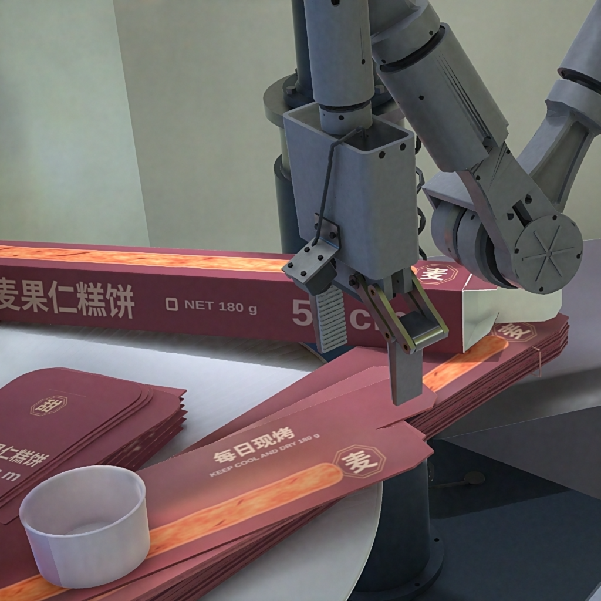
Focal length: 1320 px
**Between the flat maroon card at (40,415) and the white paper cup at (95,545), which is further from where the shot was taken?**
The flat maroon card

**Depth of point (316,526) from the viewer?**
102.6 cm

**Estimate depth: point (7,240).**
136.0 cm

**For this image, determine the depth of point (520,253).**
94.3 cm

**Which sits further from the lens, point (356,201) or point (572,161)?**
Point (572,161)

